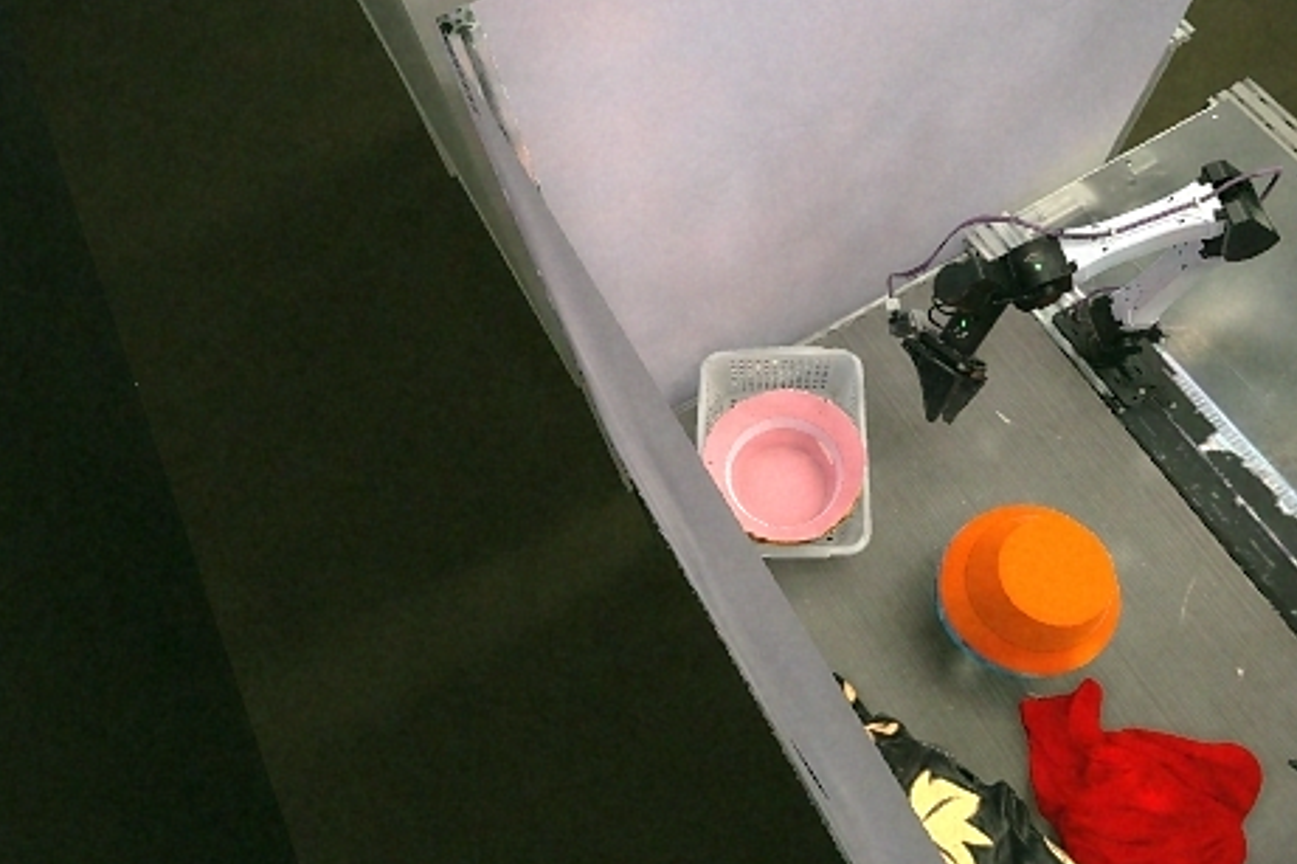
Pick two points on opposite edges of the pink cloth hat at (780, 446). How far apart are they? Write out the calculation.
Actual span: about 23.1 cm
Endpoints: (751, 400), (829, 525)
Apparent span = sqrt((829 - 751)^2 + (525 - 400)^2) = 147 px
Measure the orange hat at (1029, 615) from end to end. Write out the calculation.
Actual span: about 22.9 cm
Endpoints: (1029, 507), (1029, 675)
Apparent span = 675 - 507 = 168 px
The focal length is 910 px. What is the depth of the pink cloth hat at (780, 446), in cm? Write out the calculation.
Distance = focal length * actual span / apparent span = 910 * 23.1 / 147 = 143.0 cm
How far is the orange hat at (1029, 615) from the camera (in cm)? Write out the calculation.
Distance = focal length * actual span / apparent span = 910 * 22.9 / 168 = 124.0 cm
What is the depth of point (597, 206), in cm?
108.9
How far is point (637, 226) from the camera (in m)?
1.159
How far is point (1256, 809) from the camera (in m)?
1.272
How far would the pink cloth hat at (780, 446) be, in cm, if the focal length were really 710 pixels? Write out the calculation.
Distance = focal length * actual span / apparent span = 710 * 23.1 / 147 = 111.6 cm
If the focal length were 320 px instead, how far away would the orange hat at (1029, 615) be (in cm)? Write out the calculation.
Distance = focal length * actual span / apparent span = 320 * 22.9 / 168 = 43.6 cm
